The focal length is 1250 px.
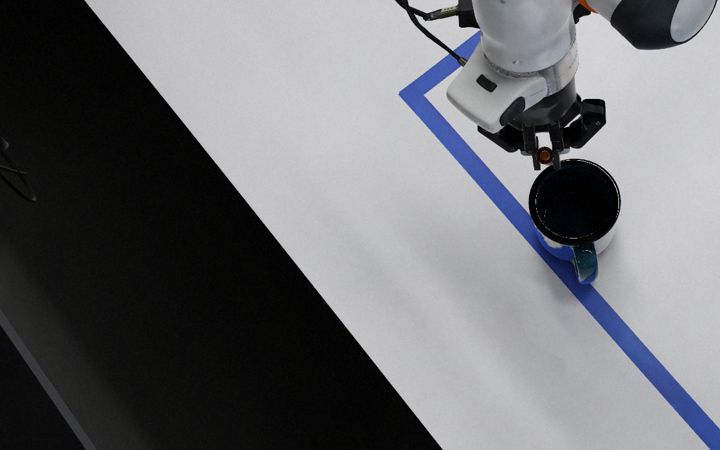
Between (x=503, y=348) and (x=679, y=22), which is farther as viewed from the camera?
(x=503, y=348)

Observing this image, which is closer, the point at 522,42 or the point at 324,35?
the point at 522,42

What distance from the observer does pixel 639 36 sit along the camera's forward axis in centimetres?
107.7

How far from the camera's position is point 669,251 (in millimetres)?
1488

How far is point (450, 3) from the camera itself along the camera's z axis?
1630 mm

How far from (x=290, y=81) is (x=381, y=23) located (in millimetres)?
142

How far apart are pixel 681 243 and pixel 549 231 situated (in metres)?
0.180

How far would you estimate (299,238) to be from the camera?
157.1 centimetres

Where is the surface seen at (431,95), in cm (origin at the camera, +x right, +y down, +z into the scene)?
(9.1, -16.6, 159.7)

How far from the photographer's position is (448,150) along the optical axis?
157.1cm

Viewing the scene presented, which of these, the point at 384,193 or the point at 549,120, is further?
the point at 384,193

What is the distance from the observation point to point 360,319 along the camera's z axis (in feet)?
5.012

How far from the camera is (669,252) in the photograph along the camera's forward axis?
1487 millimetres

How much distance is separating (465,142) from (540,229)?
0.642 feet

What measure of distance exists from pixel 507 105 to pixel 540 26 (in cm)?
9.2

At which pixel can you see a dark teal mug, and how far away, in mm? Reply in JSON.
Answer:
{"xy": [568, 217], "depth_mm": 1506}

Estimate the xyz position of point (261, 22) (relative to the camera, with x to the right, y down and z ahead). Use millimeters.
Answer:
(-132, -271, 1668)

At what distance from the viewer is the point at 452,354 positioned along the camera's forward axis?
1.496 metres
